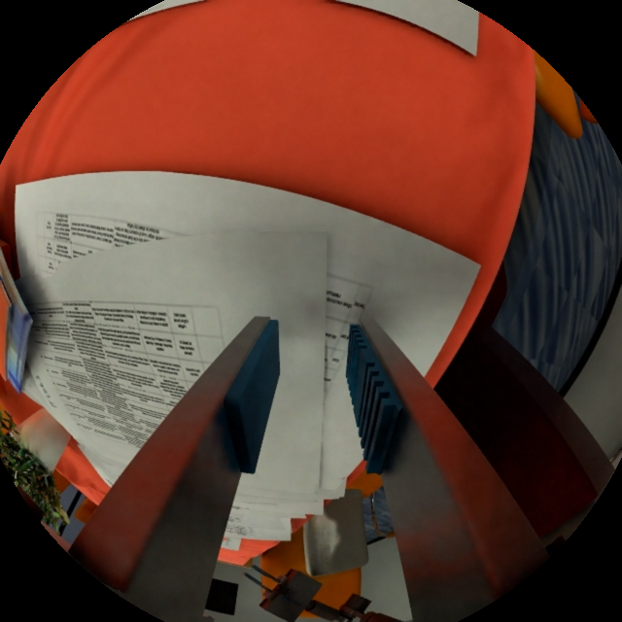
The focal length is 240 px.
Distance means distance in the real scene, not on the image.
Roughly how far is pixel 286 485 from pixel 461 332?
0.606ft

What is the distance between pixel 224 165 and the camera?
84mm

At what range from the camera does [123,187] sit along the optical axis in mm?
79

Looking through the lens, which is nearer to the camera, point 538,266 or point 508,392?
point 508,392

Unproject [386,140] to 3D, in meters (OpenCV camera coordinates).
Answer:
(0.032, -0.071, 0.078)

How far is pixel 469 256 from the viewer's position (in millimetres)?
97

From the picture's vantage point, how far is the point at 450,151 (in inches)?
3.02

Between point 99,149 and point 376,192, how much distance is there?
0.503 feet

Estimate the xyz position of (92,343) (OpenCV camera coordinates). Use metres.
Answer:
(-0.155, 0.023, 0.117)

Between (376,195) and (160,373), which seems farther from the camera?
(160,373)

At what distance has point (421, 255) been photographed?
0.089m

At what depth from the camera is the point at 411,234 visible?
0.280 ft

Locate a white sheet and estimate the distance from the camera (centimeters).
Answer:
(362, 259), 9.1 centimeters

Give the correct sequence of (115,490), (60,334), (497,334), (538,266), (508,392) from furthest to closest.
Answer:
(538,266) > (497,334) > (508,392) > (60,334) > (115,490)

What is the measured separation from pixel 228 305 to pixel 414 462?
0.093 meters

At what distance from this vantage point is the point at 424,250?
8.8 cm

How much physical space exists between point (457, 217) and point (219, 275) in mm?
112

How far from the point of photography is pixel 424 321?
0.101 meters
